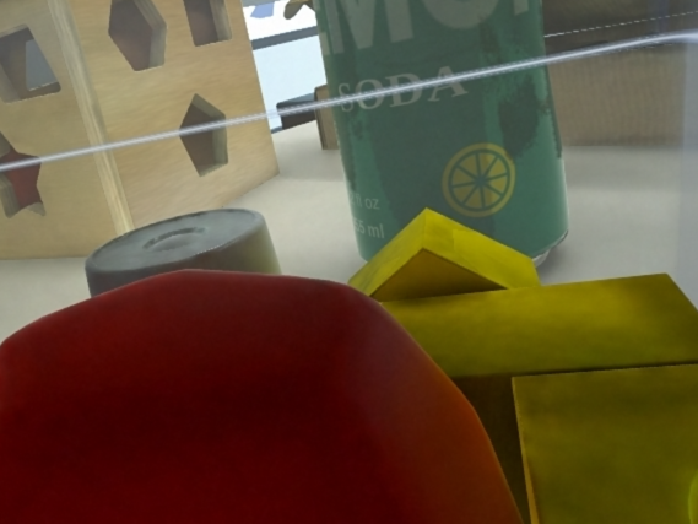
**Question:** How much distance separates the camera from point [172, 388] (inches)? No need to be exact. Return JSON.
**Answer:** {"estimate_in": 2}

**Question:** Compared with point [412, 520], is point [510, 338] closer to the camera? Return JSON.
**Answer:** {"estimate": false}

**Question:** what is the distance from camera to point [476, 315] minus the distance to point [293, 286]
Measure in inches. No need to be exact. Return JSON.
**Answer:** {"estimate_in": 2}

